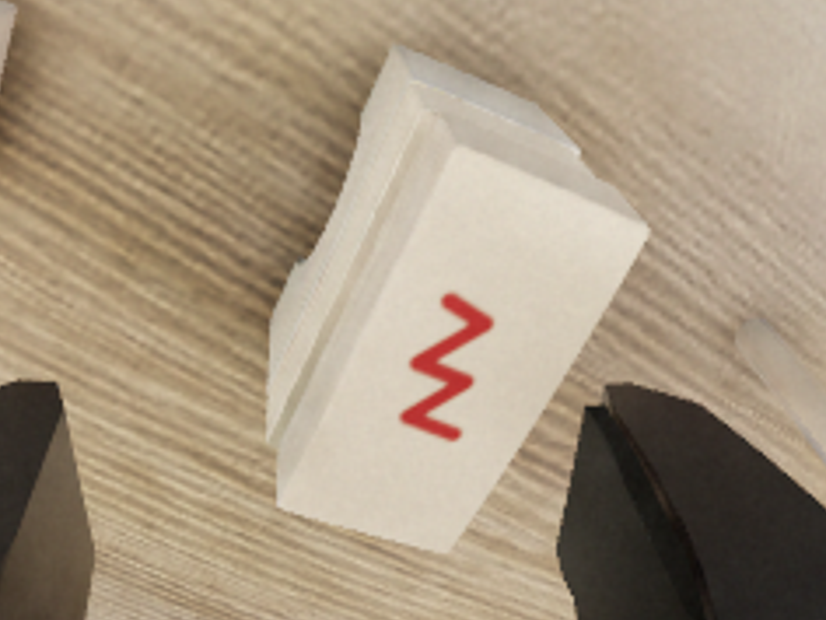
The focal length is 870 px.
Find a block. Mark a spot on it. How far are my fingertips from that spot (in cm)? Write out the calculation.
Where the fingertips would meet: pixel (330, 469), depth ≈ 8.9 cm
Block: pixel (519, 260), depth ≈ 10.7 cm
Forward = object depth - fingertip depth = 10.7 - 8.9 = 1.8 cm
Right of the fingertips ≈ 2.4 cm
Down from the fingertips ≈ -2.1 cm
Distance = √(forward² + right² + down²) = √(1.8² + 2.4² + (-2.1)²) = 3.7 cm
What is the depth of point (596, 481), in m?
0.078
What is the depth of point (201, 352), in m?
0.182
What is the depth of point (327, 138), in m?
0.163
